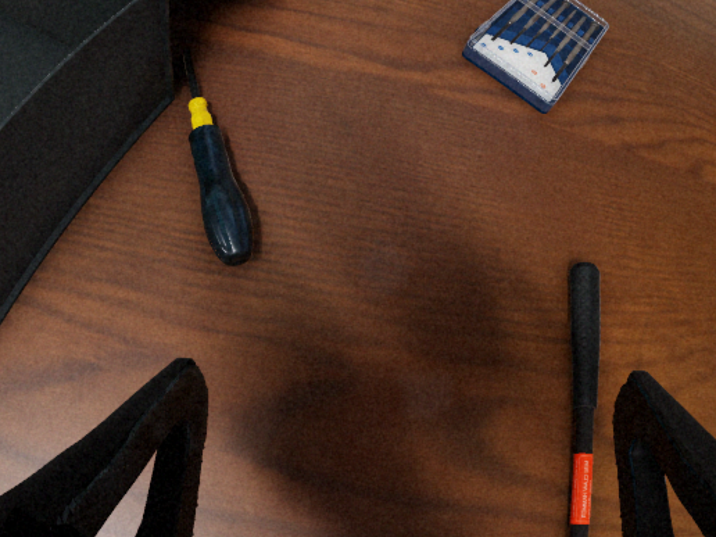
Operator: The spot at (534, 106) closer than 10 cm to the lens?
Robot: No.
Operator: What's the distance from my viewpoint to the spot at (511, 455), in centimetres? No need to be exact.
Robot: 24
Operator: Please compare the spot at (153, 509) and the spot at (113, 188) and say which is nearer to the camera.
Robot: spot at (153, 509)
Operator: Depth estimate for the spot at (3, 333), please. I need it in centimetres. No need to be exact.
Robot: 22
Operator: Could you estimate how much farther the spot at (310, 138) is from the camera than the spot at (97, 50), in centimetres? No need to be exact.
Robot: 9
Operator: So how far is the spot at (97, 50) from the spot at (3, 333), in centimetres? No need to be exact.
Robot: 13
